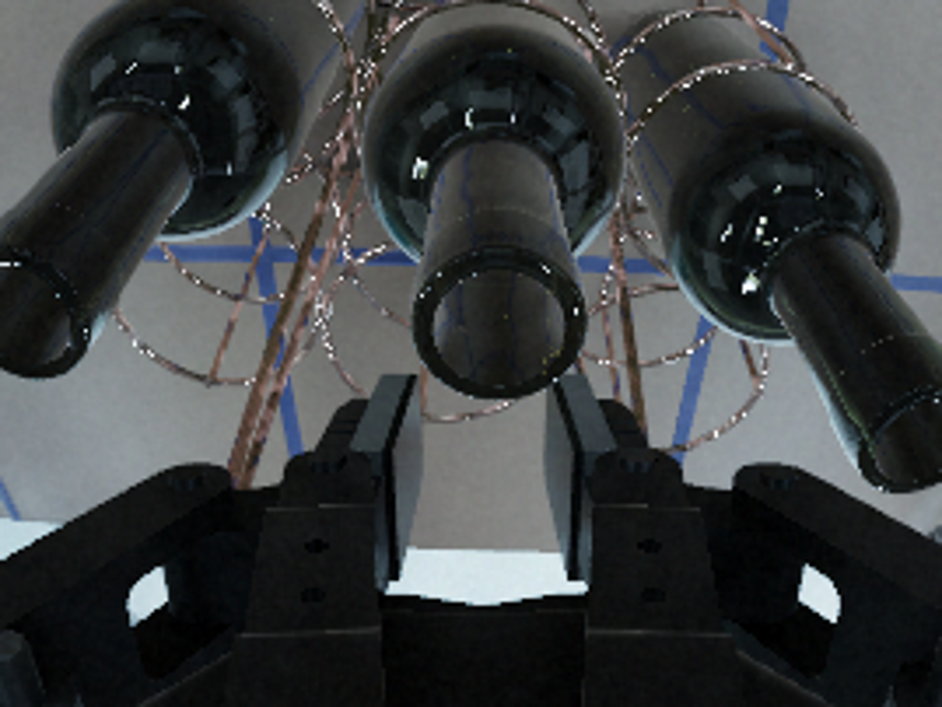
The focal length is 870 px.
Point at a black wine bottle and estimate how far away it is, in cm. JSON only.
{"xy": [520, 204], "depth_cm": 15.4}
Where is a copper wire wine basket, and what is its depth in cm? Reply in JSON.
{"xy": [355, 106], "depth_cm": 26.1}
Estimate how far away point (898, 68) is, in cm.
36.6
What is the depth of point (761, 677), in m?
0.074
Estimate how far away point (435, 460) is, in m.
0.533
